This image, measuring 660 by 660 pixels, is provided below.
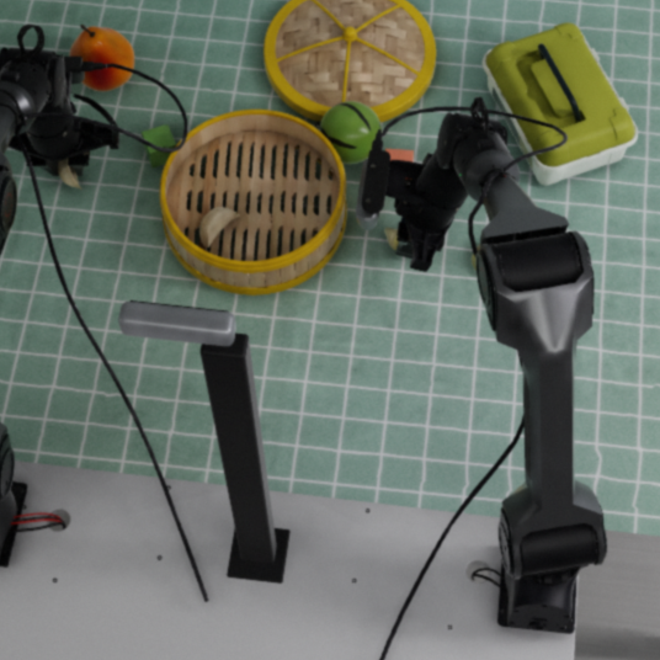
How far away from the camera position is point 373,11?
1.938 metres

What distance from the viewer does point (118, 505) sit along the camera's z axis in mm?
1671

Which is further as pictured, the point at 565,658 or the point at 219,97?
the point at 219,97

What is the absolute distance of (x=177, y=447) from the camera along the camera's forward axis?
169.6 centimetres

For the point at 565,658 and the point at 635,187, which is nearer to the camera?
the point at 565,658

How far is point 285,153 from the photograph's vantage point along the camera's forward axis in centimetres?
187.3

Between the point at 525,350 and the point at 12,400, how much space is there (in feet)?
2.109

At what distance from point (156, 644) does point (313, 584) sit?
175 mm

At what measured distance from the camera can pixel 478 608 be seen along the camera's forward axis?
1.612 m

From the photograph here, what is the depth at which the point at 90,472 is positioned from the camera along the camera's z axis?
5.543ft

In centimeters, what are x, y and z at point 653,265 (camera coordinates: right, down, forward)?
(38.2, -7.6, 179.2)

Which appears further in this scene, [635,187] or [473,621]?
[635,187]

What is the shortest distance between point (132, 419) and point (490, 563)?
0.428m

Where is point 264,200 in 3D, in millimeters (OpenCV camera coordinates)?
(-78, -154, 1810)

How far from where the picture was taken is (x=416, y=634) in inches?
63.02

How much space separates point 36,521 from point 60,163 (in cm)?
45.0

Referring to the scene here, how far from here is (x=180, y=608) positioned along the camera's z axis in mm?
1617
